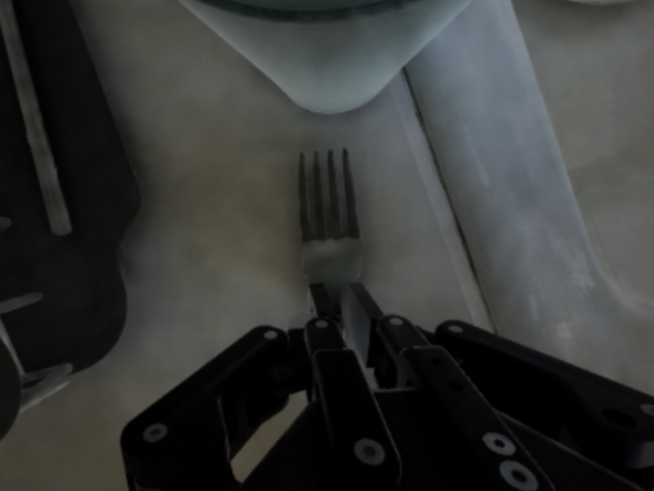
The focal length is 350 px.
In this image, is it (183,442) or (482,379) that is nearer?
(183,442)

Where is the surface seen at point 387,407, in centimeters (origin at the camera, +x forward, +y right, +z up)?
(8.9, 1.4, -4.0)

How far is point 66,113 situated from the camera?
159 mm

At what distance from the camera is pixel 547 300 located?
6.70 inches

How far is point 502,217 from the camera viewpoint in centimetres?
16.7

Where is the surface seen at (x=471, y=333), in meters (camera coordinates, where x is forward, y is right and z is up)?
(0.123, 0.046, -0.029)

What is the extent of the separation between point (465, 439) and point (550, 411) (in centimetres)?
5.7

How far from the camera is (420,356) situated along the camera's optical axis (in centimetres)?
10.0

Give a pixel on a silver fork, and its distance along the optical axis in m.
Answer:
[343, 254], 0.170 m

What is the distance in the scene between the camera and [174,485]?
0.227 ft

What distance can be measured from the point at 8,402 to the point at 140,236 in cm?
10.8

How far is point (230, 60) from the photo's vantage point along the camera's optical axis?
174 millimetres

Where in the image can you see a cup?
[306, 54]

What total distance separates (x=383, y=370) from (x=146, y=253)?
5.49 inches

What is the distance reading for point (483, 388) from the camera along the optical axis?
12.6 centimetres

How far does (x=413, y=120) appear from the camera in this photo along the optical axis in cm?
17.7

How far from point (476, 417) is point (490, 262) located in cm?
10.8
